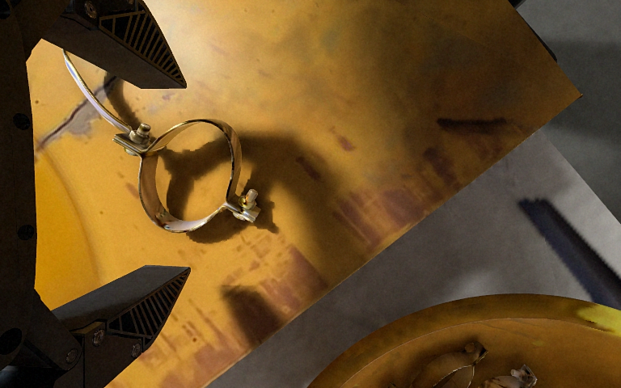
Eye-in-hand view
please estimate depth for the metal pipe clamp at column 147, row 156
Reply in plain English. Answer: Around 183 mm.
Which one is closer to the lens, the surface at column 128, row 239 or the surface at column 76, row 322, in this image? Reply in plain English. Answer: The surface at column 76, row 322, it seems.
Could you tell me how far apart the metal pipe clamp at column 147, row 156 and the surface at column 156, row 259 really are? Reply in plain English. Answer: They're about 77 mm apart.
How much distance separates the camera from the surface at column 383, row 386? Reply in plain English. Answer: It's roughly 311 mm from the lens.
Range to the surface at column 478, row 339? Reply in plain English. Answer: About 294 mm.
80 mm: is the surface at column 94, row 110 farther than that from the camera? Write 1 for yes and 0 for no. Answer: 1
